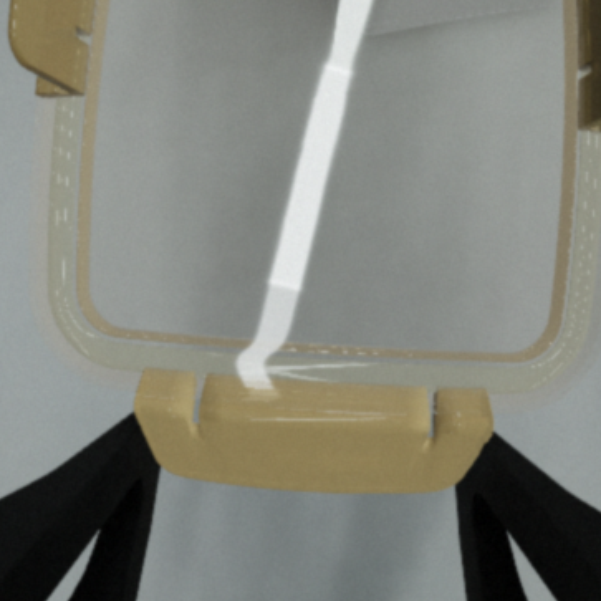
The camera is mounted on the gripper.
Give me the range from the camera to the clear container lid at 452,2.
The clear container lid at 452,2 sits about 8.4 cm away.
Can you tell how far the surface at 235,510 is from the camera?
Around 22.1 cm.
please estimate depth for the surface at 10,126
Estimated at 20.0 cm.
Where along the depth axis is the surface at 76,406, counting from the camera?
Around 21.6 cm.
